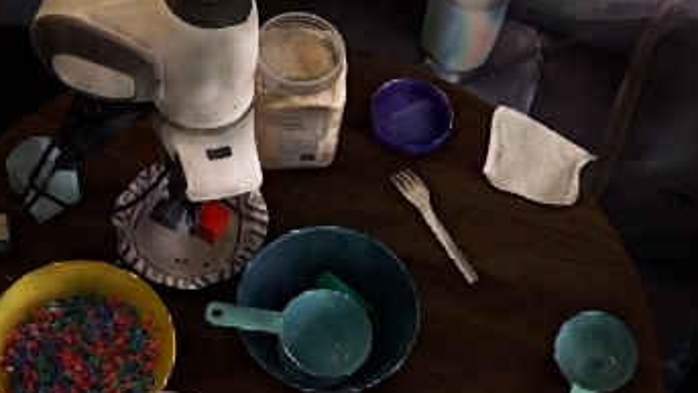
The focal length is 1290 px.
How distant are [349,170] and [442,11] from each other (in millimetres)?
993

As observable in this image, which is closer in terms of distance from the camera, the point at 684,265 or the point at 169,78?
the point at 169,78

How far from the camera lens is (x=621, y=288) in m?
1.348

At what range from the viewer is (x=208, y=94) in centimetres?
102.6

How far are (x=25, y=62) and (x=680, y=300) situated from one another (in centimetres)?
149.9

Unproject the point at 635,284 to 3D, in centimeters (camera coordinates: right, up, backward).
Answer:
(30.2, -9.2, -135.3)

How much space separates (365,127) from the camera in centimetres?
142.0

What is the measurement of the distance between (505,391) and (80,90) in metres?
0.521

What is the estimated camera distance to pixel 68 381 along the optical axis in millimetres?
1209

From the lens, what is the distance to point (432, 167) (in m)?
1.401

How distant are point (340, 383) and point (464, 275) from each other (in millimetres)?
180

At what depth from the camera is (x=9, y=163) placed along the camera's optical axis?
128.5 cm

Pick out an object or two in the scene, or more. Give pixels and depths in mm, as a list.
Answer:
- purple jar lid (414,127): 1425 mm
- white napkin (521,157): 1411 mm
- yellow bowl (5,318): 1204 mm
- teal cup (336,339): 1275 mm
- red block (210,220): 1263 mm

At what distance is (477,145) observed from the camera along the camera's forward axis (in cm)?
142.3

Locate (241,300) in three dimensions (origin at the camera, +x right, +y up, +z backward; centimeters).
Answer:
(-10.3, -9.9, -123.0)

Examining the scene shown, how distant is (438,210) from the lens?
137.4 cm

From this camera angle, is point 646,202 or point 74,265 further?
point 646,202

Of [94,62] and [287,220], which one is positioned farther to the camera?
[287,220]
